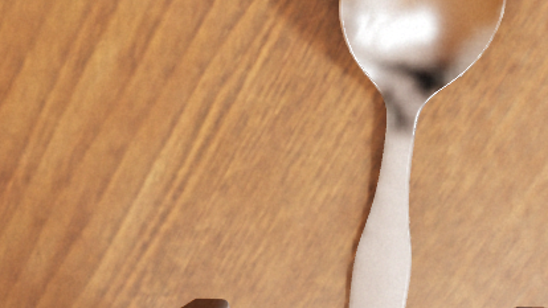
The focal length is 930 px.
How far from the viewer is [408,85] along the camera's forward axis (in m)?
0.165

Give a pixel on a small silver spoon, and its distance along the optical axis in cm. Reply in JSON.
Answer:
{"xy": [420, 29], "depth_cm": 16.1}

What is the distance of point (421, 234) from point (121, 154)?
0.059 meters

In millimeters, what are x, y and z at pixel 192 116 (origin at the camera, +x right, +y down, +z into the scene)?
(-15, -7, 172)

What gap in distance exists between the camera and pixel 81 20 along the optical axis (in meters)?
0.169

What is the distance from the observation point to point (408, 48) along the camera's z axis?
0.163 metres

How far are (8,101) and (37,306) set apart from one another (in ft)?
0.137

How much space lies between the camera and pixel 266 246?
178mm

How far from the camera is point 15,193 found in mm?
180

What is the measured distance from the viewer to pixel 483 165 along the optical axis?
0.169 m

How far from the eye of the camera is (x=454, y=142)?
16.9 cm

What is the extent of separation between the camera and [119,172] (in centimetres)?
17.7

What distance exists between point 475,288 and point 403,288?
0.014m

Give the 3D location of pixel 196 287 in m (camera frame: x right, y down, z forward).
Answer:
(-0.015, 0.026, 0.182)

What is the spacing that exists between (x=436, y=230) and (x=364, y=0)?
47 millimetres
